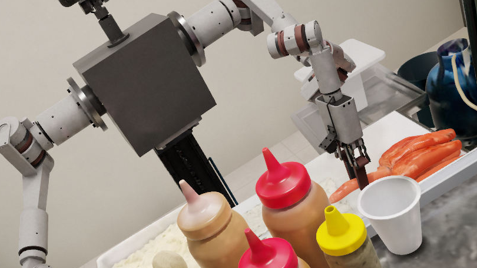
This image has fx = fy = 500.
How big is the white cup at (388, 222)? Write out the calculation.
True size ≈ 9.0 cm
Edge pixels: (388, 176), (389, 250)
Size in the image = √((389 - 388)² + (250 - 176)²) = 74 px
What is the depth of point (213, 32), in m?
1.387
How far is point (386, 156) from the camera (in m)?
1.157
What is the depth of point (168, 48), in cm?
131.4
